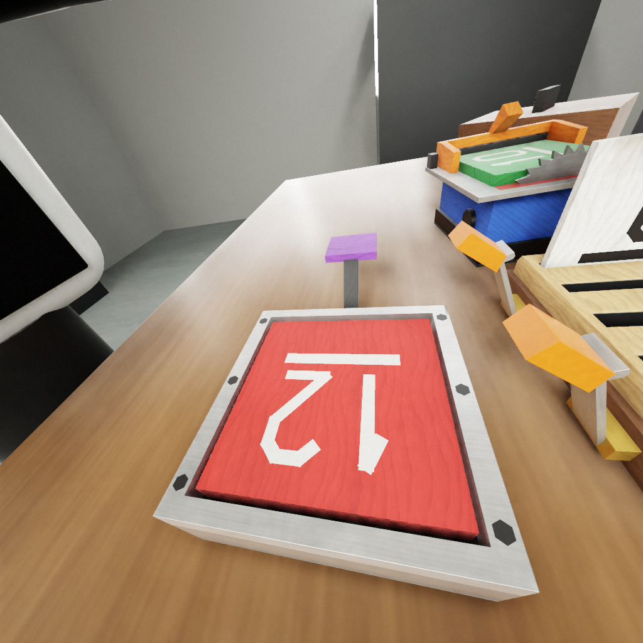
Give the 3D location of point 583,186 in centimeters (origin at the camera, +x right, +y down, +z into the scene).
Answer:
(16.6, -8.6, 16.1)

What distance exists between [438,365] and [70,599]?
0.217 metres

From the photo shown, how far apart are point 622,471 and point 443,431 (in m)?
0.098

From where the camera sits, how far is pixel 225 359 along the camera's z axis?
234 millimetres

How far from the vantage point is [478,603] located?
101 mm

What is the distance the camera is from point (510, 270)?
0.744ft

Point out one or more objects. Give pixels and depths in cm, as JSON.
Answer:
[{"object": "red gauge", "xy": [392, 451], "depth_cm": 11.0}]

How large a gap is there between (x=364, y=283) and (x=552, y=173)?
0.193m

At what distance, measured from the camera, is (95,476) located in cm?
16.8

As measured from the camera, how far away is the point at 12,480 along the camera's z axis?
0.176 m

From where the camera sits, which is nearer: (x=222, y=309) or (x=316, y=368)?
(x=316, y=368)

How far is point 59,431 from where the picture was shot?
7.97 inches

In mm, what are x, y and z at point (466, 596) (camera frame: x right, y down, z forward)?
(59, 112, 103)

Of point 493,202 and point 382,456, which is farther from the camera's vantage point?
point 493,202

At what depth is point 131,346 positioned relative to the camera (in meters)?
0.274

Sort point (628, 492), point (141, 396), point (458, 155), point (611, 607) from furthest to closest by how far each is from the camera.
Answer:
1. point (458, 155)
2. point (141, 396)
3. point (628, 492)
4. point (611, 607)

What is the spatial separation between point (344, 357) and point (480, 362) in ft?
0.352

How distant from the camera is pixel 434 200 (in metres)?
0.461
